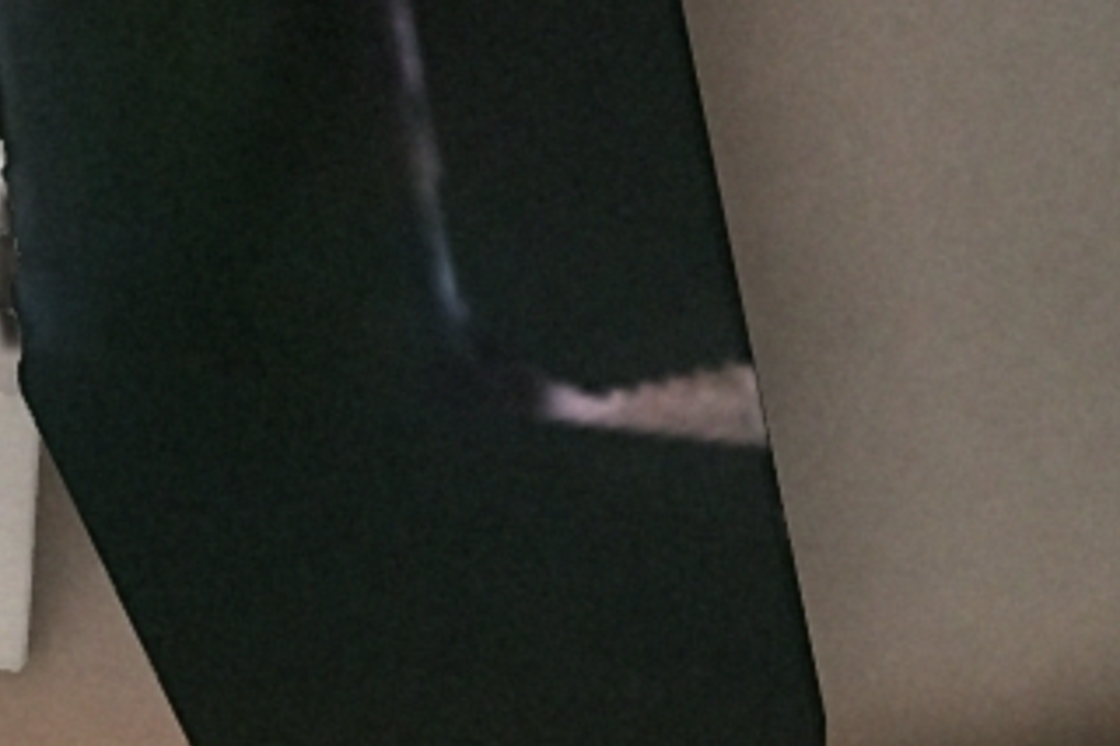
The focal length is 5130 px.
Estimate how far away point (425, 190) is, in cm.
160.7
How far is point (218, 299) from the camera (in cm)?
160.5
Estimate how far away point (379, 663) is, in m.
1.599
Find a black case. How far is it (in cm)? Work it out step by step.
Pixel: (348, 162)
Edge pixels: (10, 190), (692, 52)
Apparent size = sqrt((692 - 10)^2 + (190 - 52)^2) = 696 px
Actual size ≈ 21.8 cm
Distance from the camera = focal length * actual size / apparent size = 5130 * 21.8 / 696 = 160.7 cm
